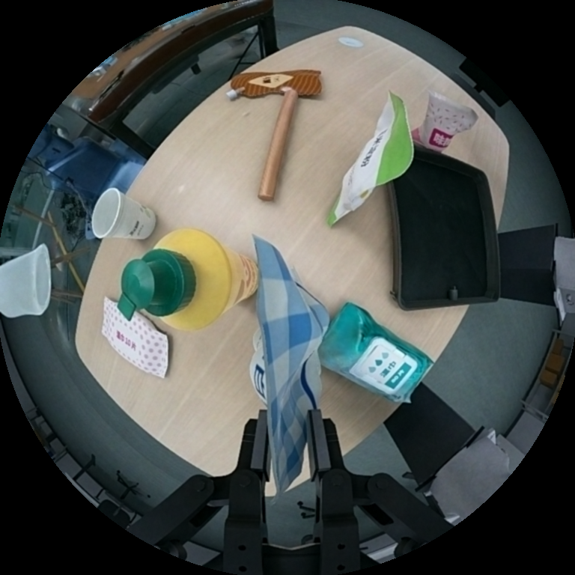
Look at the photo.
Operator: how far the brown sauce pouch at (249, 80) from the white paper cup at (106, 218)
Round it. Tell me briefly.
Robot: About 39 centimetres.
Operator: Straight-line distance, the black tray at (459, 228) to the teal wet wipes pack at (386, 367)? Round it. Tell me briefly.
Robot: Close to 30 centimetres.
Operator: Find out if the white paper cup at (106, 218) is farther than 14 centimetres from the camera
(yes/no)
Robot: yes
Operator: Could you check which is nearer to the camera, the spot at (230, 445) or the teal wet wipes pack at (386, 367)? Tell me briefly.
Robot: Looks like the teal wet wipes pack at (386, 367).
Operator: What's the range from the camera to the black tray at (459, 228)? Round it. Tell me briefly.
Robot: 27 centimetres from the camera.
